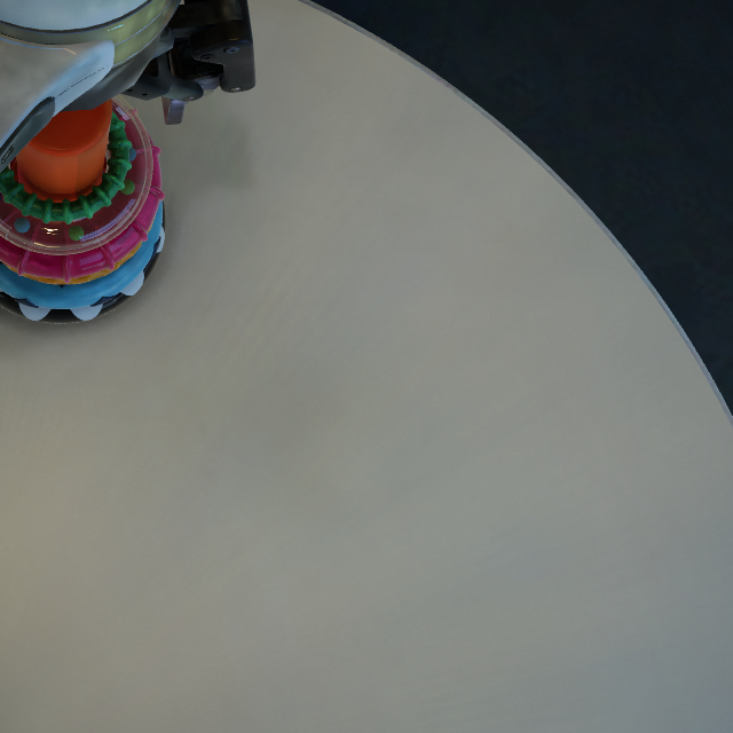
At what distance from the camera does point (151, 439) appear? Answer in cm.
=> 89.7 centimetres
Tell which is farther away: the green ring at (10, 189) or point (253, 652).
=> point (253, 652)
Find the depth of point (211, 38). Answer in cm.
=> 65.7 centimetres
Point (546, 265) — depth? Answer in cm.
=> 94.6 centimetres
